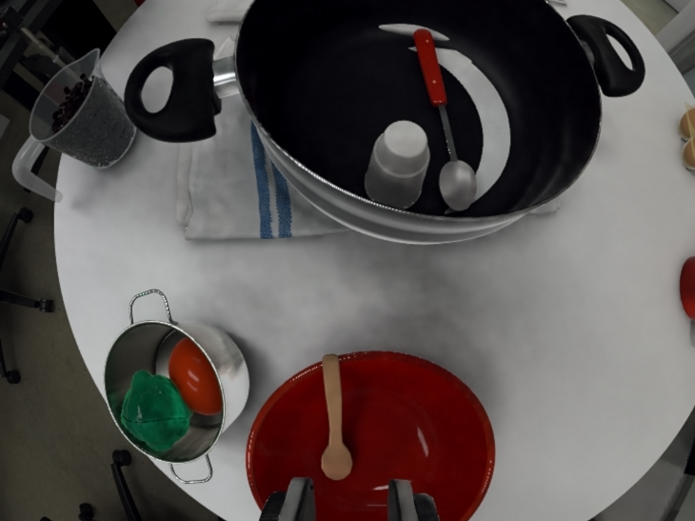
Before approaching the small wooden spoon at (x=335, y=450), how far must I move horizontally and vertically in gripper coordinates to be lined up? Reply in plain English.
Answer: To line the gripper up with the small wooden spoon at (x=335, y=450) in its own frame, it should move 1.6 centimetres left and 6.0 centimetres down.
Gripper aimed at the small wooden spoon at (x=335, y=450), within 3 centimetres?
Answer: No.
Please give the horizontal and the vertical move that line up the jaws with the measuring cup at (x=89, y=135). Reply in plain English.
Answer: The end effector points straight at the measuring cup at (x=89, y=135) after shifting 22.2 centimetres left and 17.8 centimetres up.
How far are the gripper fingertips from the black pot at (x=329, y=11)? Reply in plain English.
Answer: From the end effector fingertips to the black pot at (x=329, y=11) it is 33.8 centimetres.
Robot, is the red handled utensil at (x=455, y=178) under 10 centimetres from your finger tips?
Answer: No.
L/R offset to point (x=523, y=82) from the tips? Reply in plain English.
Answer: The arm's lateral step to align the jaws with point (x=523, y=82) is 15.1 centimetres right.
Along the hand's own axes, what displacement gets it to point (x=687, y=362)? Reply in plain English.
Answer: Measured from the fingertips in the tool frame, point (x=687, y=362) lies 38.8 centimetres right, 4.9 centimetres down and 16.0 centimetres forward.
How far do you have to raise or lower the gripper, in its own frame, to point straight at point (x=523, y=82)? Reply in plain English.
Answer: In the gripper's frame, point (x=523, y=82) sits relative to its pointing line, up or down, at 23.7 centimetres up.
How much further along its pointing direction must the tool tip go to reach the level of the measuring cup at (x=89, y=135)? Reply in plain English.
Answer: For the fingertips to be even with the measuring cup at (x=89, y=135), the arm must advance 11.5 centimetres.
